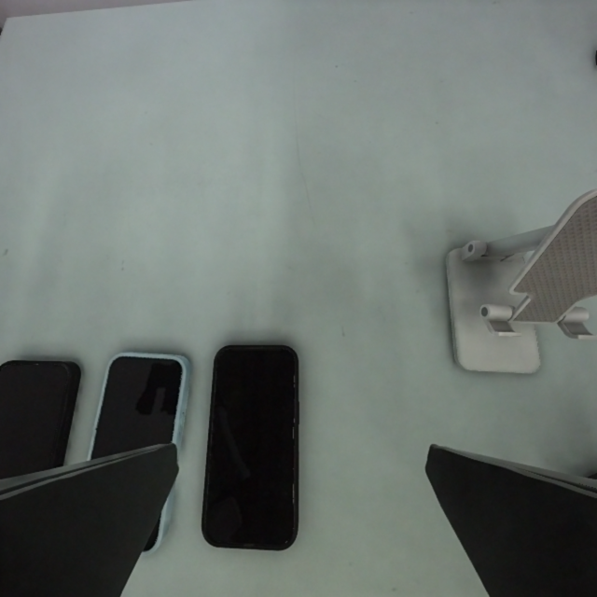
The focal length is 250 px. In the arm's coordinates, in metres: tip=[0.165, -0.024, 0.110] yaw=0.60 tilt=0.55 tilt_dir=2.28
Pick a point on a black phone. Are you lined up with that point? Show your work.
Black phone: at (251, 386)
Where the gripper would land: (310, 386)
Error right in the picture ≈ -0.051 m
Error up in the picture ≈ 0.001 m
Picture right, in the arm's axes = (cos(yaw), sin(yaw)) = (cos(0.60), sin(0.60)) = (0.825, 0.565)
Picture up, in the arm's axes = (-sin(yaw), cos(yaw)) = (-0.565, 0.825)
Move = error right * picture right + error up * picture up = -0.051 * (0.825, 0.565) + 0.001 * (-0.565, 0.825) = (-0.043, -0.028) m
Target = tip + move = (0.165, -0.024) + (-0.043, -0.028) = (0.122, -0.052) m
Length of the move = sqrt((-0.043)^2 + (-0.028)^2) = 0.051 m
Lined up (within 0.02 m)? 0.051 >= 0.02, so no
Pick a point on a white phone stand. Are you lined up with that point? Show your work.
White phone stand: at (487, 286)
Where the gripper would land: (310, 386)
Error right in the picture ≈ 0.160 m
Error up in the picture ≈ 0.088 m
Picture right, in the arm's axes = (cos(yaw), sin(yaw)) = (cos(0.60), sin(0.60)) = (0.825, 0.565)
Picture up, in the arm's axes = (-sin(yaw), cos(yaw)) = (-0.565, 0.825)
Move = error right * picture right + error up * picture up = 0.160 * (0.825, 0.565) + 0.088 * (-0.565, 0.825) = (0.082, 0.163) m
Target = tip + move = (0.165, -0.024) + (0.082, 0.163) = (0.247, 0.139) m
Length of the move = sqrt(0.082^2 + 0.163^2) = 0.182 m
Lined up (within 0.02 m)? 0.182 >= 0.02, so no
